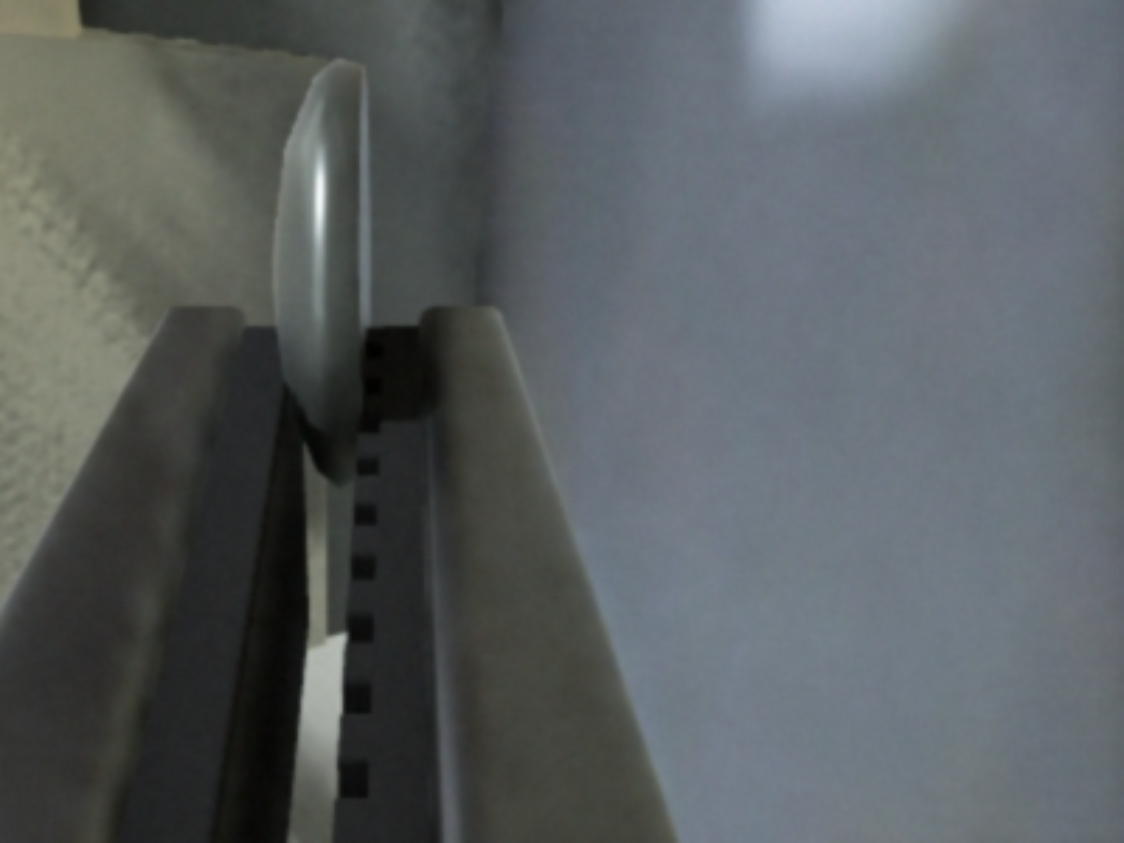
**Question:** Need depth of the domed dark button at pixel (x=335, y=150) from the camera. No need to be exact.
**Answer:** about 0.07m

